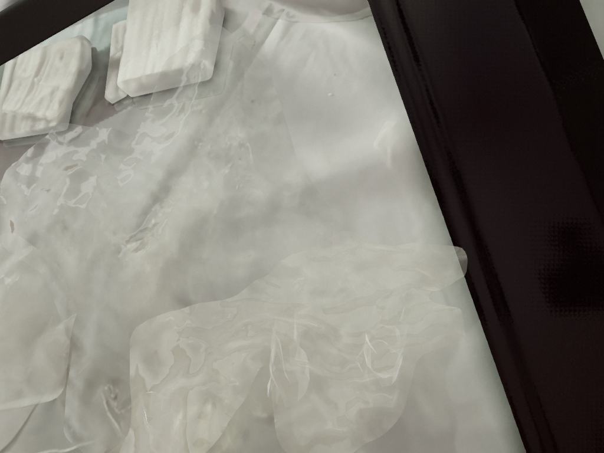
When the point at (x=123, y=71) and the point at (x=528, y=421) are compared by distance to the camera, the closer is the point at (x=528, y=421).
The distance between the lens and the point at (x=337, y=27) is 26.8 cm.
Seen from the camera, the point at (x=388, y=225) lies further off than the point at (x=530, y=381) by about 5.6 cm.
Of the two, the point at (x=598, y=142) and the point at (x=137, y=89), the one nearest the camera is the point at (x=598, y=142).
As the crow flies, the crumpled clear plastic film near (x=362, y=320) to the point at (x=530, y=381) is 10.7 cm.
